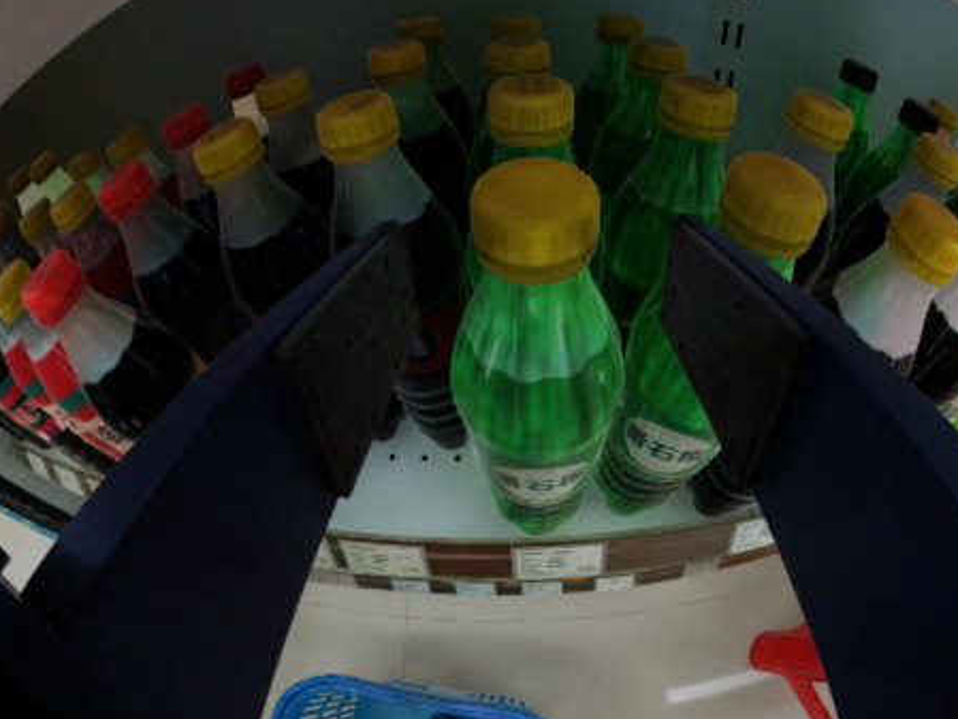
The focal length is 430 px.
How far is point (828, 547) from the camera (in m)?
0.033
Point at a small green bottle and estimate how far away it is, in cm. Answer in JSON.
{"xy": [536, 395], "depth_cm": 11.5}
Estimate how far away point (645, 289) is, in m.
0.180
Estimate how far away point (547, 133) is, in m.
0.127
